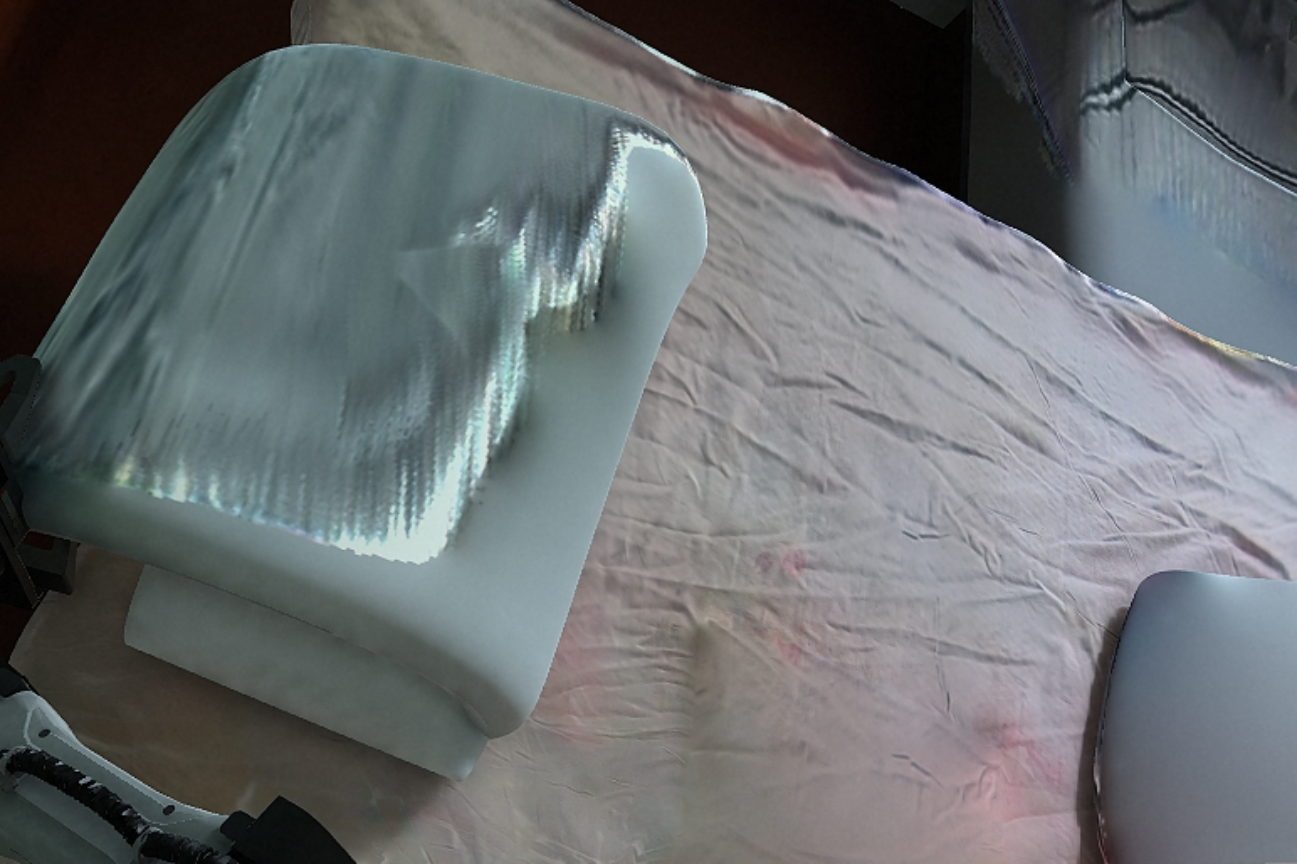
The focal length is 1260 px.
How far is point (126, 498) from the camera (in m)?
0.677
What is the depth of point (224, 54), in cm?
141.5
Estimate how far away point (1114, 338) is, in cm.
130.4
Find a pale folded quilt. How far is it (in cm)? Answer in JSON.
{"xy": [387, 365], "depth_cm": 74.6}
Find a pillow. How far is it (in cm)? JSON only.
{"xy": [1277, 711], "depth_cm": 113.2}
